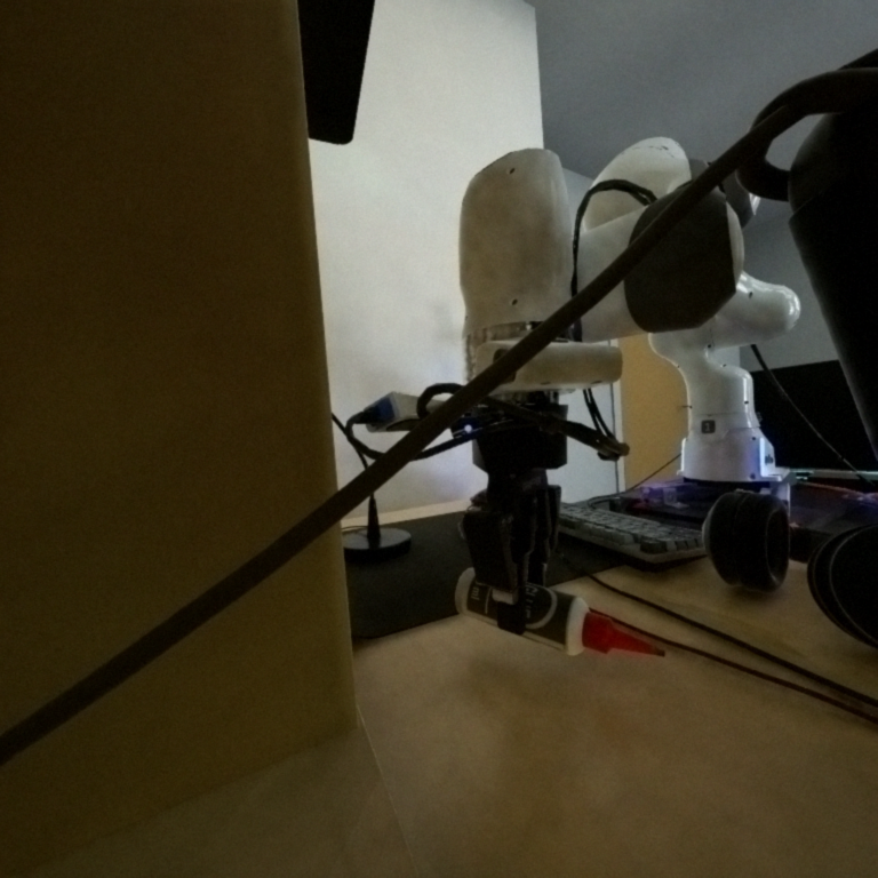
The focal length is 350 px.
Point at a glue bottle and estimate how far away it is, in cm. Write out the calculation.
Pixel: (560, 633)
Endpoints: (546, 646), (561, 592)
Span in pixels = √((561 − 546)² + (646 − 592)²) = 56 px
Physical span ≈ 4.0 cm
Depth = focal length × physical span ÷ span in pixels = 350 × 4.0 ÷ 56 = 25.0 cm
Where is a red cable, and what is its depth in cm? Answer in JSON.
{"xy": [752, 672], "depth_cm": 24.1}
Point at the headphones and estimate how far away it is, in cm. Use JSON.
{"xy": [732, 544], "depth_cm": 34.6}
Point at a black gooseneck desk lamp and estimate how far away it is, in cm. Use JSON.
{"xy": [398, 544], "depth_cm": 53.0}
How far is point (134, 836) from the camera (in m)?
0.157
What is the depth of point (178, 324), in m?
0.171
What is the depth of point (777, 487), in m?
0.714
